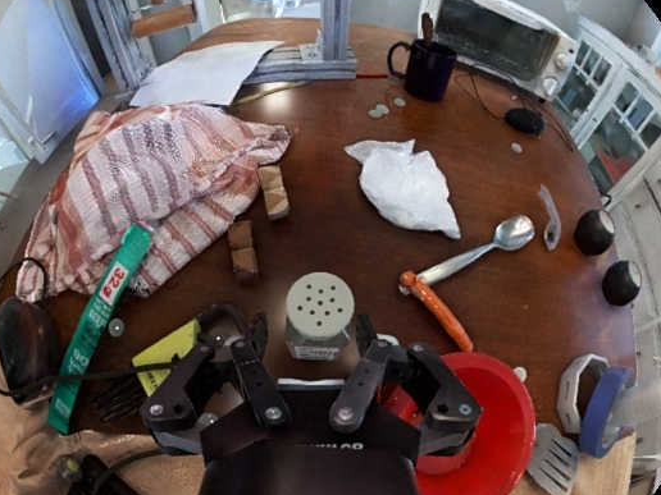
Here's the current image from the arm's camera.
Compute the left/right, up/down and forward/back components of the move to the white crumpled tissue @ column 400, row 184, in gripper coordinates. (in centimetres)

right 9.6 centimetres, then up 8.8 centimetres, then forward 13.8 centimetres

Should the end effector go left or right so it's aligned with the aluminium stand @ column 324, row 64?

right

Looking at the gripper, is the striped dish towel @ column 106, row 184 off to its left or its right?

left

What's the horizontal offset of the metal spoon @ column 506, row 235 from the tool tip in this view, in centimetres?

right 24.1 centimetres

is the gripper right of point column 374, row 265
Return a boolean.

false

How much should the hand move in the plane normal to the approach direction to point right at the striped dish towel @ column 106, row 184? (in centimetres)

left 22.1 centimetres, then up 10.2 centimetres

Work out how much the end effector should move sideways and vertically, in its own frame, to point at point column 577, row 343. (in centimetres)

right 32.6 centimetres, then down 7.4 centimetres

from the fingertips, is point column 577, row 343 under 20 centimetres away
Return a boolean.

false

